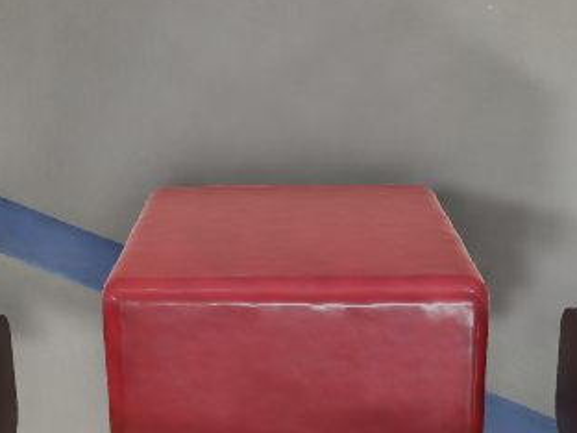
more remote of the spot at (553, 13) and the spot at (457, 393) ... the spot at (553, 13)
range to the spot at (147, 86) ... 6.3 in
straight-line distance the spot at (553, 13) to the spot at (174, 119) ... 2.6 in
nearer the camera, the spot at (263, 315) or the spot at (185, 45) ... the spot at (263, 315)
